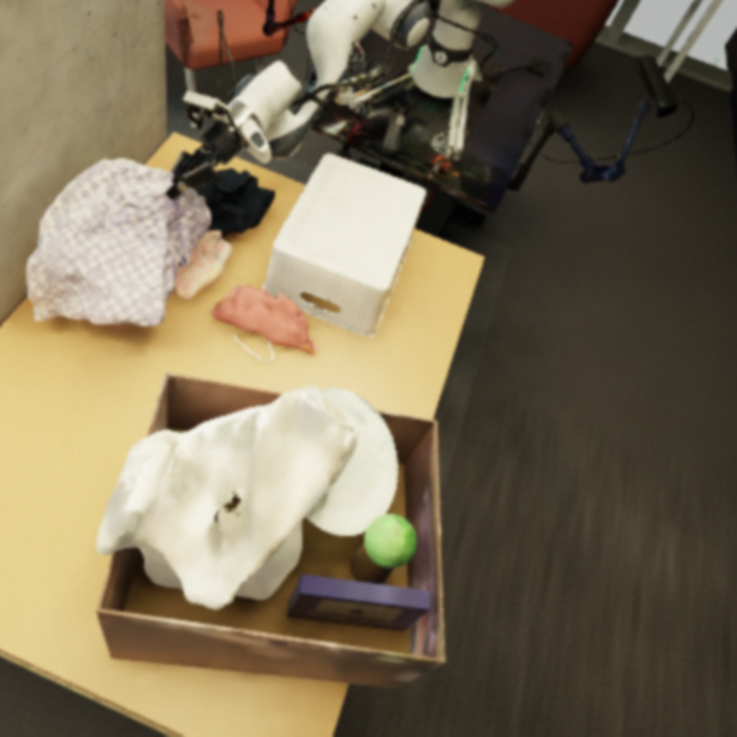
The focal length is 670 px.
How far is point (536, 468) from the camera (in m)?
2.290
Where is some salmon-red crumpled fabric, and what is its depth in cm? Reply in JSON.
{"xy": [289, 325], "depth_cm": 147.4}
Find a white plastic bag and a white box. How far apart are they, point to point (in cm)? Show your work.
White plastic bag: at (177, 514), depth ~ 94.2 cm
White box: at (334, 222), depth ~ 154.5 cm
Offset across the image ~ 54.7 cm
Depth offset = 154.5 - 94.2 = 60.3 cm
Total distance = sqrt(offset across the image**2 + depth offset**2) = sqrt(54.7**2 + 60.3**2) = 81.4 cm
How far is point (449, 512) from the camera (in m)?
2.137
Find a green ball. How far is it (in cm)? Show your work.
Pixel: (380, 540)
Edge pixels: (389, 513), (389, 568)
Size in the image = 568 - 513 = 55 px
True size ~ 7.7 cm
Distance from the camera = focal length * true size / size in the image = 670 * 7.7 / 55 = 93.8 cm
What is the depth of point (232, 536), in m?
0.908
